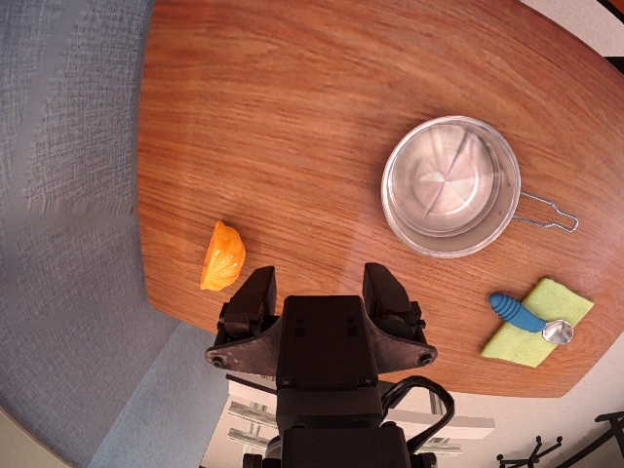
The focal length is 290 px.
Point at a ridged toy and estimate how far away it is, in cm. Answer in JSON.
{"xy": [226, 251], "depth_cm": 21.5}
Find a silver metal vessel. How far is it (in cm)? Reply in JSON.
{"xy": [466, 168], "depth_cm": 19.2}
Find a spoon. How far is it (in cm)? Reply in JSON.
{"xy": [555, 335], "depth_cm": 23.5}
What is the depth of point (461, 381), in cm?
29.8
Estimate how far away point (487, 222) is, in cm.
19.6
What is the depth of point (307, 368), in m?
0.075
